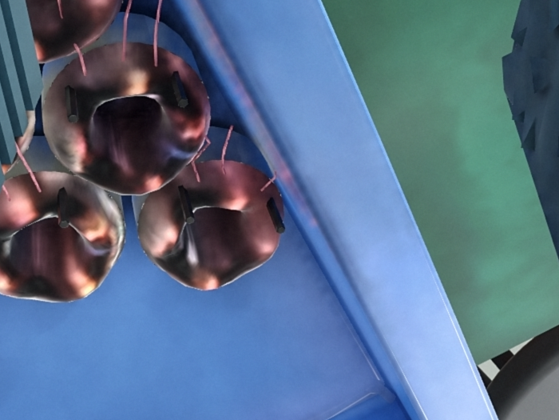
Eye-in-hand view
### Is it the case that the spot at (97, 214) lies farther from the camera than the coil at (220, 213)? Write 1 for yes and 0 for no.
0

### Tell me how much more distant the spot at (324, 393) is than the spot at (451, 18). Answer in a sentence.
Depth-wise, the spot at (324, 393) exceeds the spot at (451, 18) by 6.7 centimeters.

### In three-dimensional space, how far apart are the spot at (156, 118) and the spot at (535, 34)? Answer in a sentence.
The Euclidean distance from the spot at (156, 118) to the spot at (535, 34) measures 13.0 centimeters.

